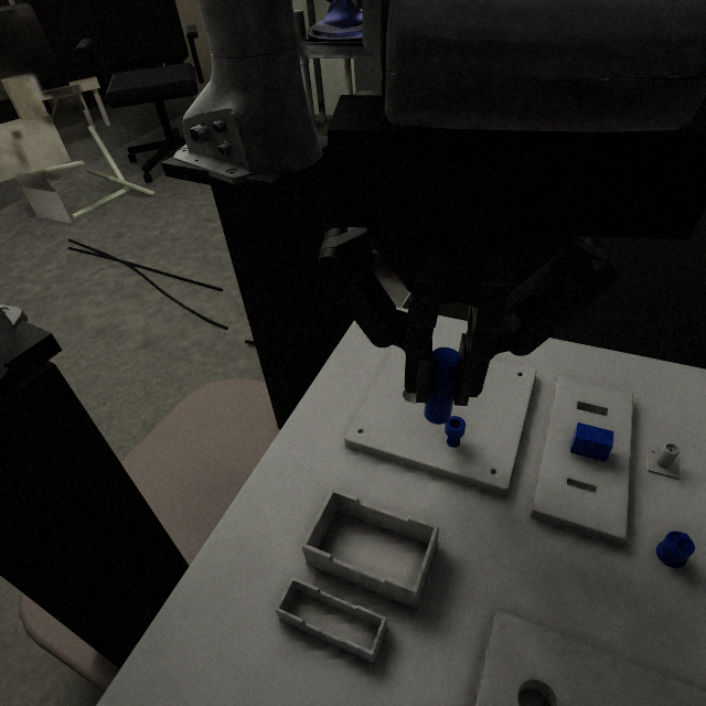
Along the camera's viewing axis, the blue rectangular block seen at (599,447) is 0.302 m out.
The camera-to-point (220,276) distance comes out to 2.133 m.
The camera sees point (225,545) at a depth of 0.296 m.
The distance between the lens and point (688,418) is 0.338 m.
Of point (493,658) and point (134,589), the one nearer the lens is point (493,658).
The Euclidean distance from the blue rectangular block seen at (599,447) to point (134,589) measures 0.585 m.
